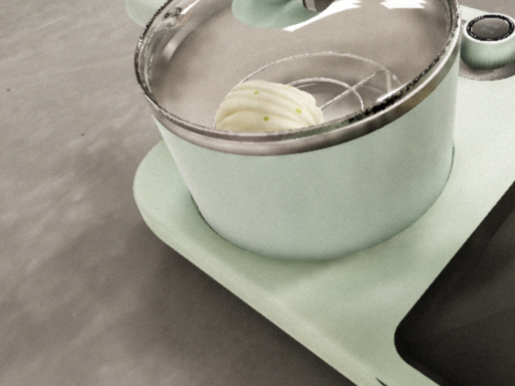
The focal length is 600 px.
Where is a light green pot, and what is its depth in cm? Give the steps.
Location: (327, 218)
Edge pixels: (190, 191), (455, 116)
Span in the image = √((455 - 190)² + (191 - 116)²) = 275 px
True span ≈ 13.3 cm
Distance from the camera = focal length × true span / span in the image = 600 × 13.3 / 275 = 29.0 cm
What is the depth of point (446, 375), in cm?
26.1
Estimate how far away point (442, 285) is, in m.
0.29
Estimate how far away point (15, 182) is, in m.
0.48
